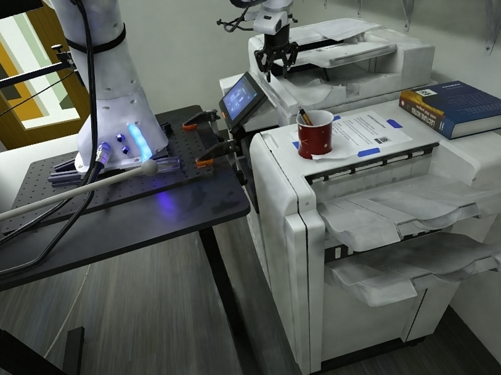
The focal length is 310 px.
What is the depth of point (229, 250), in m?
1.962
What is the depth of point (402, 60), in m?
0.940
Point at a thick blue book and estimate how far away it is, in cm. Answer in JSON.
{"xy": [430, 103], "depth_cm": 83.7}
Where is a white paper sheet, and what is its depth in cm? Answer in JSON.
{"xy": [354, 140], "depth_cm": 83.4}
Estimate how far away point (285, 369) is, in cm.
137.7
